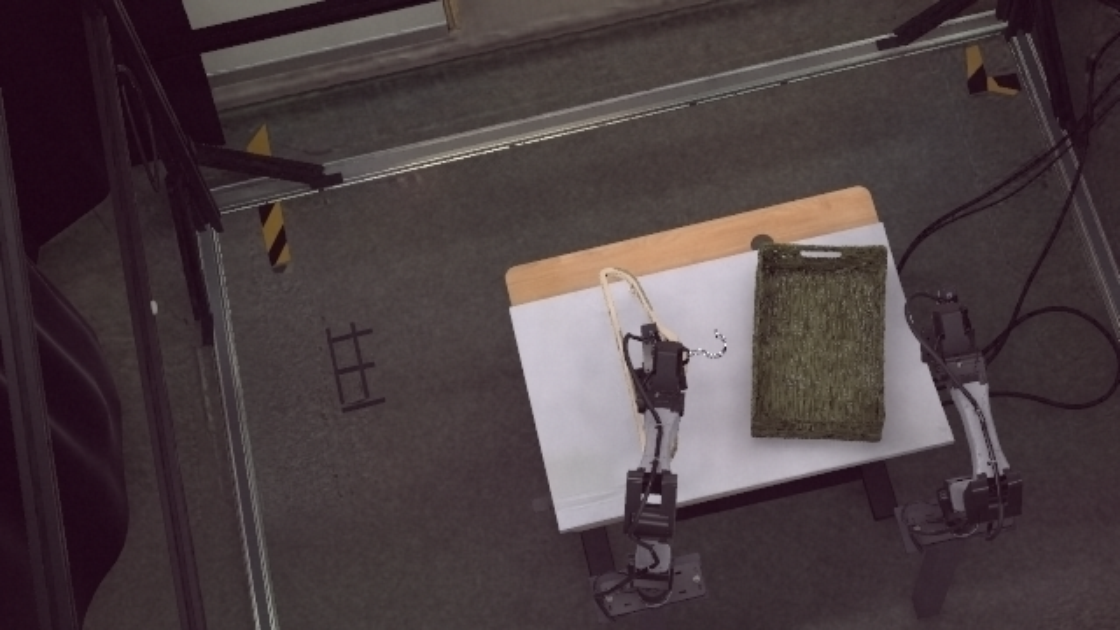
Before I do anything, I need to know how wide the green woven basket at pixel 793,412 is.
a. 0.13m
b. 0.57m
c. 0.27m
d. 1.21m
c. 0.27m
how long is the green woven basket at pixel 793,412 actually, not in the image
a. 0.40m
b. 0.72m
a. 0.40m
